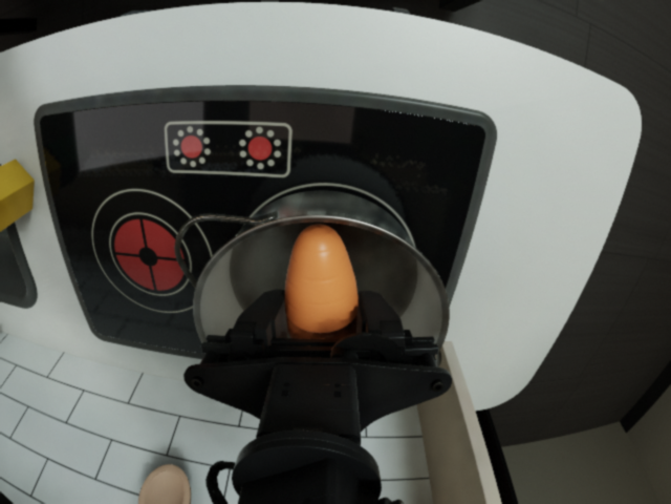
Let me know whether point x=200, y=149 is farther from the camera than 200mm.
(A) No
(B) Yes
A
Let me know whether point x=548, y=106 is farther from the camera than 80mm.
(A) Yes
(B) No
A
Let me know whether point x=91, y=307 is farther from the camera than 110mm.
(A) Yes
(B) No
A
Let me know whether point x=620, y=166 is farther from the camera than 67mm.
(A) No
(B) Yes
B
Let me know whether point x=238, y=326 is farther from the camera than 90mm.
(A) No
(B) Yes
B
